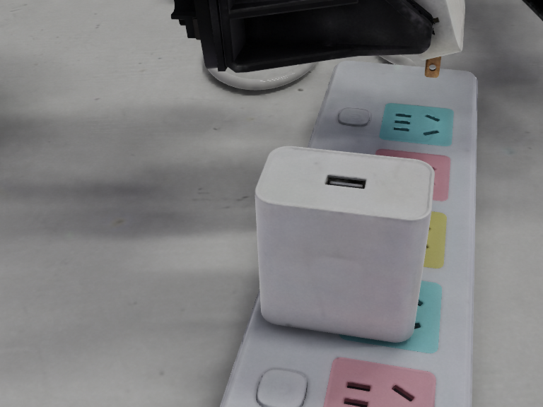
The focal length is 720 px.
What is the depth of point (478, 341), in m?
0.287
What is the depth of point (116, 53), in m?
0.487
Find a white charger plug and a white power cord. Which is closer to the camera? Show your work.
White charger plug: at (327, 256), depth ~ 22.8 cm
White power cord: at (242, 81), depth ~ 43.8 cm
Compare the depths: 22.8 < 43.8
Closer: white charger plug
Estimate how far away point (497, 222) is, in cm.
34.3
